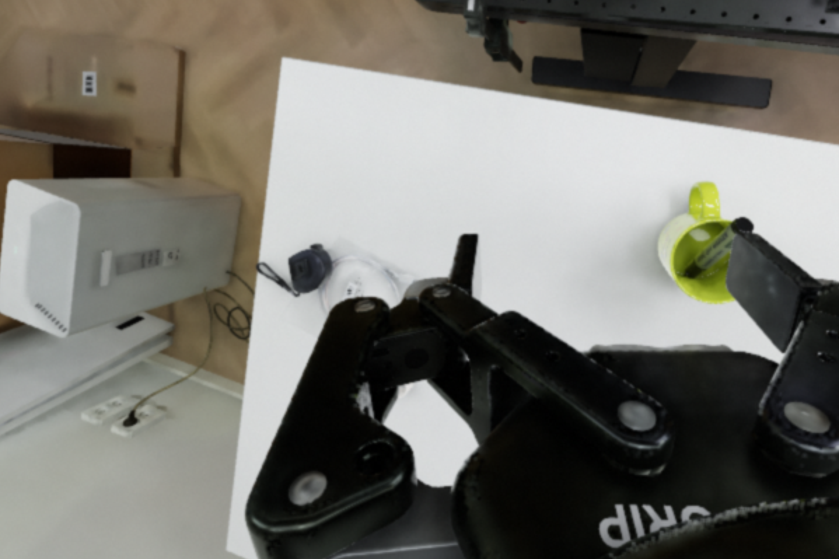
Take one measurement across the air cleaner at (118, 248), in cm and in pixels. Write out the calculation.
Real span: about 38.6 cm
Opposite edges: (118, 177), (118, 319)
Span in the image = 319 - 177 = 142 px
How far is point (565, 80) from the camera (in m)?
1.162
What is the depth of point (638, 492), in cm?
6.7
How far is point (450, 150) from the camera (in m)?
0.594
